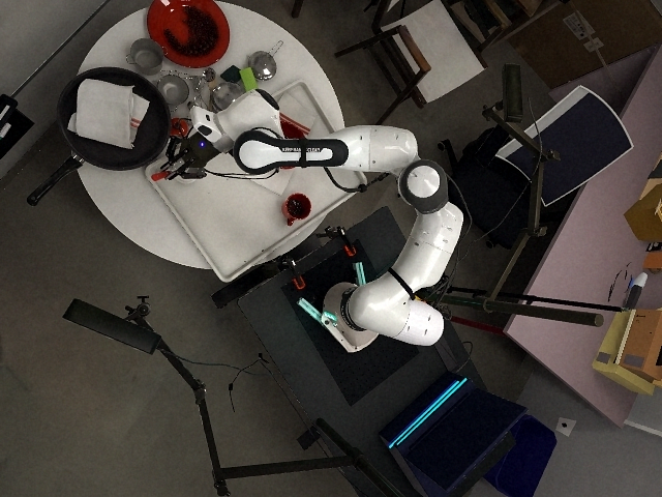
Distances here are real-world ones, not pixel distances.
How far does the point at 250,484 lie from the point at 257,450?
0.530 ft

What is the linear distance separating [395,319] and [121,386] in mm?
1551

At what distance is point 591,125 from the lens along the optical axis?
1.93 m

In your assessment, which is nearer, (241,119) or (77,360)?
(241,119)

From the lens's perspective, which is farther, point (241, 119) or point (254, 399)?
point (254, 399)

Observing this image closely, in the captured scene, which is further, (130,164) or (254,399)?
(254,399)

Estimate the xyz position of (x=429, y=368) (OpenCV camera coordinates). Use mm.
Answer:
(348, 421, 1573)

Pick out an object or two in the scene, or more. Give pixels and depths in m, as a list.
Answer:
- black frying pan (150, 143): 1.424 m
- red plate (157, 23): 1.431 m
- chair (438, 34): 2.259 m
- grey round container (145, 56): 1.429 m
- white cloth (103, 99): 1.295 m
- small gray bowl (172, 83): 1.445 m

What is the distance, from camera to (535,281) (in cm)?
196.3

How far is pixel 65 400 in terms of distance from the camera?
195.2 centimetres

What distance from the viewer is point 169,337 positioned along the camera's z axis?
2.11 m

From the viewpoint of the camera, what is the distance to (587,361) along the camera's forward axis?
2061mm

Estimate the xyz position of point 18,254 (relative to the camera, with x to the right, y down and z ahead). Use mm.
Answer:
(-1335, 24, 1904)

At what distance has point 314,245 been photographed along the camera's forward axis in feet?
7.59

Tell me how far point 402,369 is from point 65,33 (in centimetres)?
157.7

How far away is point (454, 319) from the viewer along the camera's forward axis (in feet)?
7.90

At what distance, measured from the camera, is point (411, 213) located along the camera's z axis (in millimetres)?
2603

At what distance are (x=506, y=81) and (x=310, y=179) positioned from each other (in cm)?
73.9
